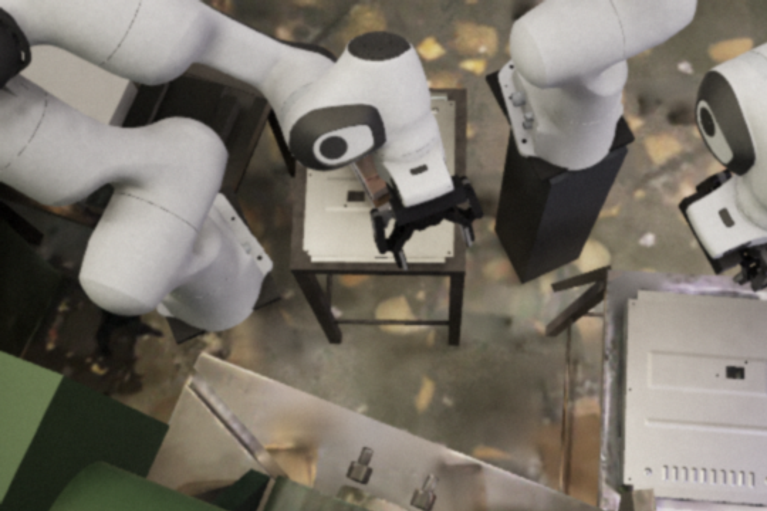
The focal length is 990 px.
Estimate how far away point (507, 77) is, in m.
1.621
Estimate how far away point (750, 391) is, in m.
1.448
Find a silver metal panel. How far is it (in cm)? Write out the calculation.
Position in the image: (744, 430)
Endpoints: (707, 499), (712, 296)
Size in pixels = sqrt((712 - 707)^2 + (499 - 296)^2) = 203 px
Actual size ≈ 29.9 cm
Distance from the camera = focal length * actual size / size in pixels = 990 * 29.9 / 203 = 145.8 cm
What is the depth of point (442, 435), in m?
2.091
